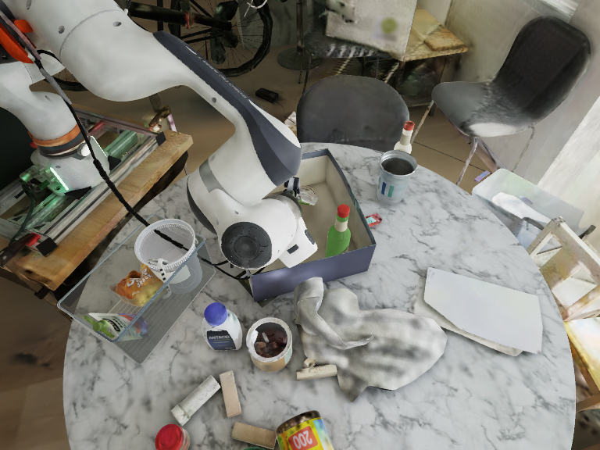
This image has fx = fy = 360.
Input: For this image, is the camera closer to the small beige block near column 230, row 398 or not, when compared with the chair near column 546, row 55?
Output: Yes
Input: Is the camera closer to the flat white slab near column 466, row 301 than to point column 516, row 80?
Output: Yes
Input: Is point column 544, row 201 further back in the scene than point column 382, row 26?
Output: No
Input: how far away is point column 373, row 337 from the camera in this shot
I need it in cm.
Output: Approx. 66.6 cm
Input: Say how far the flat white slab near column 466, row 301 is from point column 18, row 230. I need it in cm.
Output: Approx. 107.8 cm
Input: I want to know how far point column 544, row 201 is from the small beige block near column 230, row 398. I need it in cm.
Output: Approx. 171.5 cm
